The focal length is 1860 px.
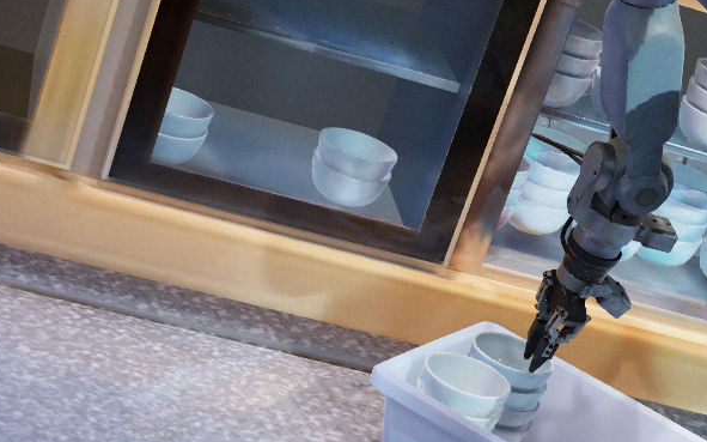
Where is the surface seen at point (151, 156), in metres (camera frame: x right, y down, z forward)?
(-0.258, -0.082, 2.373)

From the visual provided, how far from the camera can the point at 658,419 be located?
239.9cm

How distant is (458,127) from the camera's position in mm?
2411

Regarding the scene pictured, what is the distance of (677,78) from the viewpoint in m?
2.08

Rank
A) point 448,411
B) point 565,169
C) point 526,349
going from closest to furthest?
point 448,411 → point 526,349 → point 565,169

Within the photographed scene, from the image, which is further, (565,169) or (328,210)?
(565,169)

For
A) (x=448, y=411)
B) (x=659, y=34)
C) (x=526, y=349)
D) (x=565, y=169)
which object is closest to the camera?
(x=659, y=34)

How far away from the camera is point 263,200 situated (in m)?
2.42

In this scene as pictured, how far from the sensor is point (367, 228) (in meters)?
2.45

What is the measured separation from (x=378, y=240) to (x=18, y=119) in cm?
49.5

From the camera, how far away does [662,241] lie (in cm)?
225.1

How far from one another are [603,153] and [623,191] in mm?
49

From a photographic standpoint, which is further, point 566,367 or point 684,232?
point 684,232

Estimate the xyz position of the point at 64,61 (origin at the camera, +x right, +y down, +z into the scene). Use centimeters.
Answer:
(-36.0, -19.8, 231.1)

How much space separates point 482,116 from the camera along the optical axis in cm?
241.0

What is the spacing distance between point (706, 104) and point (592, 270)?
0.42 meters

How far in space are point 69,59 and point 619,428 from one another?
85.0 cm

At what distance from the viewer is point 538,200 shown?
8.769ft

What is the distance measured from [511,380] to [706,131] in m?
0.47

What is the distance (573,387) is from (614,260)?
0.27 meters

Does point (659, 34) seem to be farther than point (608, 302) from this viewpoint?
No

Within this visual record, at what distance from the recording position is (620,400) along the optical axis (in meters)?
2.42

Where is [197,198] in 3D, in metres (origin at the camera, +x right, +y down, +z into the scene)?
(-0.201, -0.029, 2.404)
